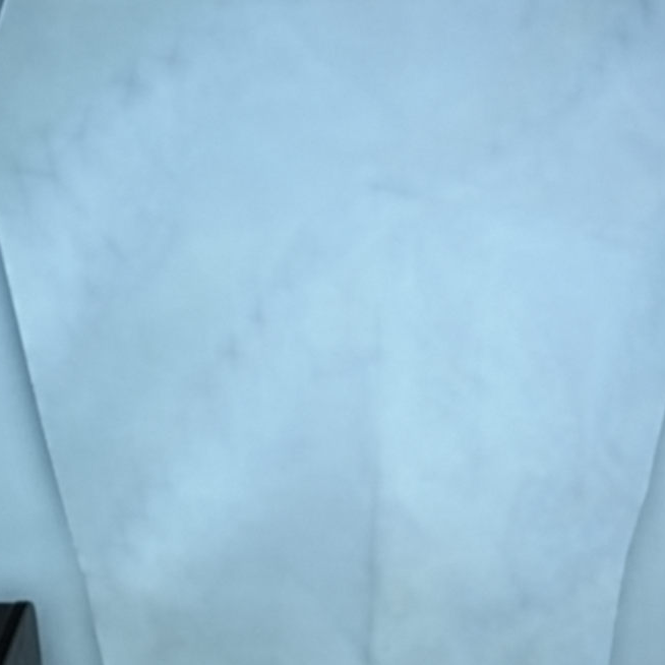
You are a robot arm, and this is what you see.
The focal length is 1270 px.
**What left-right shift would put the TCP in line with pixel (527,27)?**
right by 19 millimetres

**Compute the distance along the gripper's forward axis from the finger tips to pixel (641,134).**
around 13 millimetres

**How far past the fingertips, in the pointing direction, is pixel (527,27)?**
around 9 millimetres

